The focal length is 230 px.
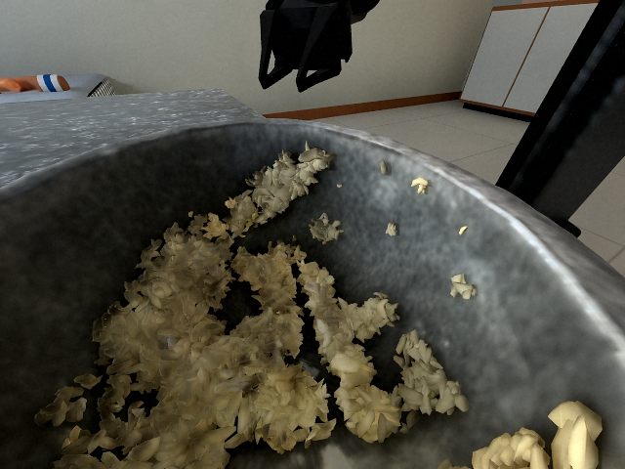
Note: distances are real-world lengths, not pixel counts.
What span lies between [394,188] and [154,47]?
78.85 inches

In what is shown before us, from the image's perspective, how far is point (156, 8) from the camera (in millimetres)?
1322

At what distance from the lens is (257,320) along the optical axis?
65mm

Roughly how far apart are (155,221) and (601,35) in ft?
2.056

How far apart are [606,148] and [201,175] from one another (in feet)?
2.026

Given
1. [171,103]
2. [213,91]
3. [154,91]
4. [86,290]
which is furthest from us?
[154,91]

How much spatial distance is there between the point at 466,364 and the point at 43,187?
85 millimetres

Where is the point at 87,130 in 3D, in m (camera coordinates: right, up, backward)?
(-0.366, 0.169, -0.377)

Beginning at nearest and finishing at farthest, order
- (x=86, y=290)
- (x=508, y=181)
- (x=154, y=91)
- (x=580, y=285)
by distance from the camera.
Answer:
(x=580, y=285)
(x=86, y=290)
(x=508, y=181)
(x=154, y=91)

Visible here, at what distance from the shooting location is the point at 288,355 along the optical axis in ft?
0.203

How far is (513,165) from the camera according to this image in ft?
1.586

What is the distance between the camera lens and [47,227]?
4.4 cm

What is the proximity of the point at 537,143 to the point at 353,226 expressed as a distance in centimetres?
55.9

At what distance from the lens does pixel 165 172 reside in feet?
0.204

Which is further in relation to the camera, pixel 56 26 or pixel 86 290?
pixel 56 26

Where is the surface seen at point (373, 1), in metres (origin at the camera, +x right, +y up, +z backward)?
(0.082, 0.312, -0.311)

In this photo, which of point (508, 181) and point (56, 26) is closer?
point (508, 181)

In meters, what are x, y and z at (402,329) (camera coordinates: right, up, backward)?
(0.023, -0.025, -0.060)

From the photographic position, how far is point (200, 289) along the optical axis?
2.78 inches

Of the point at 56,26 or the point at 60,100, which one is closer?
the point at 60,100

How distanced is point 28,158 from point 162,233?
39.2 cm

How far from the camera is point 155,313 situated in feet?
0.195

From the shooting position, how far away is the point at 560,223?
47.7 centimetres
